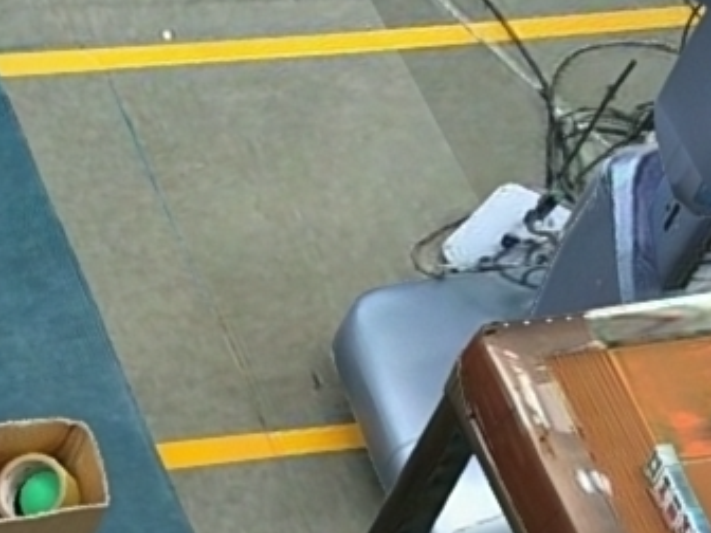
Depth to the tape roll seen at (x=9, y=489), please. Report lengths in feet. 12.8
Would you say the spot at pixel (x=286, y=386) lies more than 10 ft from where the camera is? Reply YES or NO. YES
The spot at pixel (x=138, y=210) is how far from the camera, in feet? 17.6
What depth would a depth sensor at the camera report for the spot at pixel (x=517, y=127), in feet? 18.8
